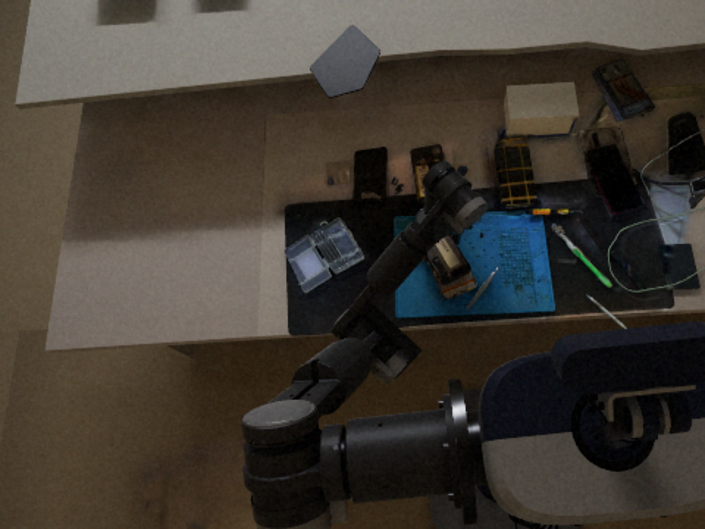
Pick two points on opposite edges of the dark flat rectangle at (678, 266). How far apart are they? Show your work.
Real span ≈ 10.2 cm
Edge pixels: (674, 244), (683, 289)
Span in the image = sqrt((683 - 674)^2 + (289 - 244)^2) = 46 px
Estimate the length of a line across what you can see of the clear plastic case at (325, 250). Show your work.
Real span ≈ 15.0 cm
Edge pixels: (293, 270), (352, 235)
Span in the image = sqrt((352 - 293)^2 + (270 - 235)^2) = 69 px
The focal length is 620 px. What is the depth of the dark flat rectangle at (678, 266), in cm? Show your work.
Distance = focal length * real span / span in the image = 620 * 10.2 / 46 = 137.5 cm
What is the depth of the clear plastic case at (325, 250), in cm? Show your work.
Distance = focal length * real span / span in the image = 620 * 15.0 / 69 = 134.8 cm
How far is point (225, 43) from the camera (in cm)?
130.8
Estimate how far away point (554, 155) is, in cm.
143.2
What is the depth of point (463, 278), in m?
1.320
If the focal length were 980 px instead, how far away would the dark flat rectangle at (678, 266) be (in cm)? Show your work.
Distance = focal length * real span / span in the image = 980 * 10.2 / 46 = 217.3 cm
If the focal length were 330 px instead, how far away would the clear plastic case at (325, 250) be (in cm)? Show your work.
Distance = focal length * real span / span in the image = 330 * 15.0 / 69 = 71.7 cm
